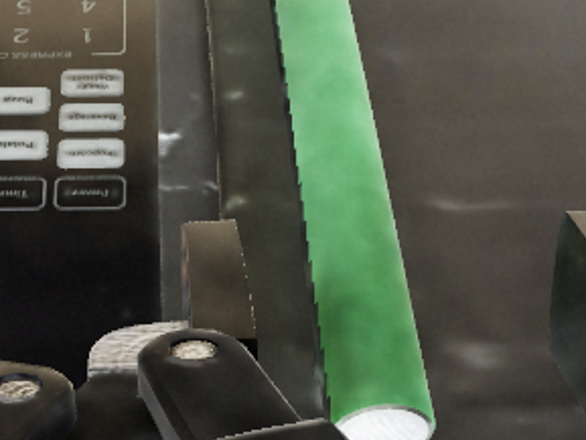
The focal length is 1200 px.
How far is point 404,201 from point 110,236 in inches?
2.21

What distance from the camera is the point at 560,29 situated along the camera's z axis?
27.5 centimetres

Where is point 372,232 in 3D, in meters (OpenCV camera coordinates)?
(0.012, 0.002, 0.185)

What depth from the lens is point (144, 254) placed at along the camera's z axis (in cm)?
22.0

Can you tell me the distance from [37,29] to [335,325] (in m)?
0.125

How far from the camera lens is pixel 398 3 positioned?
10.92 inches

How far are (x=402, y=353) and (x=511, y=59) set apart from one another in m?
0.114

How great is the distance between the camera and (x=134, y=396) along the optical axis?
0.127m

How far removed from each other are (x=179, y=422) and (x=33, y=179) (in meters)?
0.130

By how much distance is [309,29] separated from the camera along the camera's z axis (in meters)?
0.219

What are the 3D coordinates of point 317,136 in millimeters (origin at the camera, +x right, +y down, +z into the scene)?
(4, -14, 200)

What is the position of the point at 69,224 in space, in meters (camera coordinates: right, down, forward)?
(-0.042, 0.001, 0.224)

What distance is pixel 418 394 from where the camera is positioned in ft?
0.545

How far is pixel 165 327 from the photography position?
142 millimetres

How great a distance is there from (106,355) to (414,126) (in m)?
0.126

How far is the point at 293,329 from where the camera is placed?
208 mm

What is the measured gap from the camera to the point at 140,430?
121 millimetres
